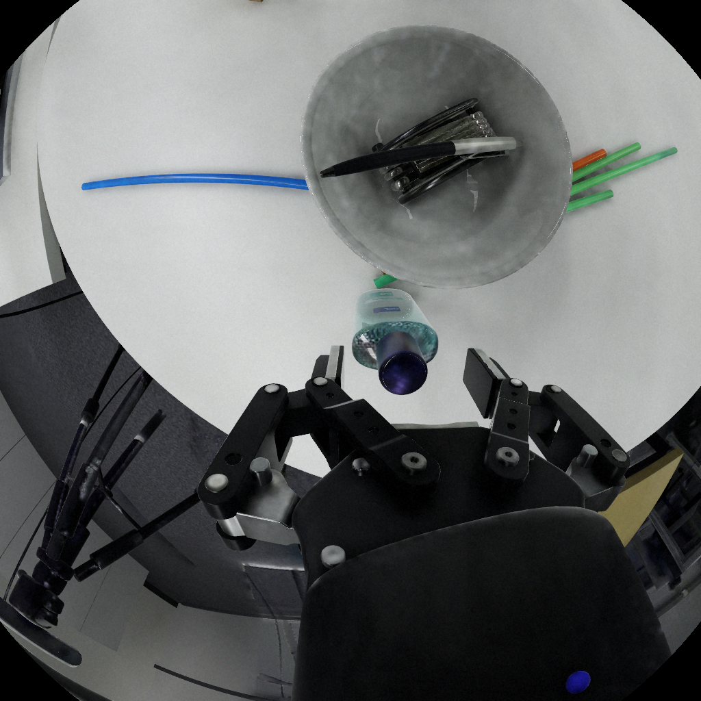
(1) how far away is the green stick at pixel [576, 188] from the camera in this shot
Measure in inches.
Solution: 7.3in
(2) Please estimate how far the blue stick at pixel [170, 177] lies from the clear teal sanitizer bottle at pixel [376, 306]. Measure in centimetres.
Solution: 19.9cm
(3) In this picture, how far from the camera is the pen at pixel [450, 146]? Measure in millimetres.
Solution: 135mm
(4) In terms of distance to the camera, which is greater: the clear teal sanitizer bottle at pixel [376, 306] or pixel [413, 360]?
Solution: the clear teal sanitizer bottle at pixel [376, 306]
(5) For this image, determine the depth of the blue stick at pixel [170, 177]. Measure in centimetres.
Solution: 19.1cm
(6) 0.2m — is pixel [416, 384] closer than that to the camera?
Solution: yes
